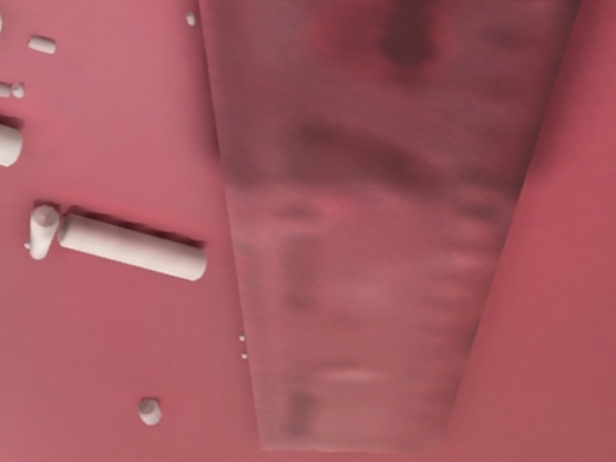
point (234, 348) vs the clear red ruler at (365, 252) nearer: the clear red ruler at (365, 252)
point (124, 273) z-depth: 20.2 cm
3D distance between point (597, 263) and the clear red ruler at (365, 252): 3.6 cm
